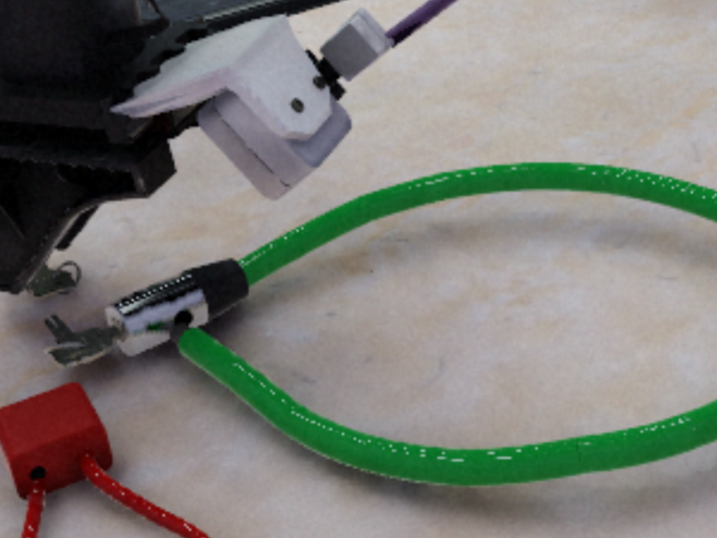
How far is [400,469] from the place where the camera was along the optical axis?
448mm

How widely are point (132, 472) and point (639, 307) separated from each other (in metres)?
0.201

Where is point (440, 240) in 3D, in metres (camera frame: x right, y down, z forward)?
(0.035, -0.012, 0.587)

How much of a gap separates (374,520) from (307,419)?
4.5 cm

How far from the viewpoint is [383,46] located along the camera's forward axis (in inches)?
19.03

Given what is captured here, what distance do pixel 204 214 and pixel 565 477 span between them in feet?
0.833

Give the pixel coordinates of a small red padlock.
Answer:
(39, 433)

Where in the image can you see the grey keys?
(84,350)

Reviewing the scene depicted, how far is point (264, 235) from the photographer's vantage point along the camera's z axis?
0.607 m

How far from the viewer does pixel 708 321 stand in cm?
51.8

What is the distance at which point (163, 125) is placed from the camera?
0.494 m

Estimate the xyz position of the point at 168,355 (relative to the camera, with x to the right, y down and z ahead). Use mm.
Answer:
(-74, 34, 536)

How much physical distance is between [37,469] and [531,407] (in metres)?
0.172

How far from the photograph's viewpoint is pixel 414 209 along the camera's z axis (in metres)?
0.612

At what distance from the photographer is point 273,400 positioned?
484 millimetres

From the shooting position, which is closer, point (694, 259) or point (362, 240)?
point (694, 259)

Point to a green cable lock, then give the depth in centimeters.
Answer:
(178, 295), 53.4 centimeters

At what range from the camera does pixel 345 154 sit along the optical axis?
2.180 feet

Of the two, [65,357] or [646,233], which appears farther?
[646,233]

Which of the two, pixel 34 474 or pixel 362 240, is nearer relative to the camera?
pixel 34 474
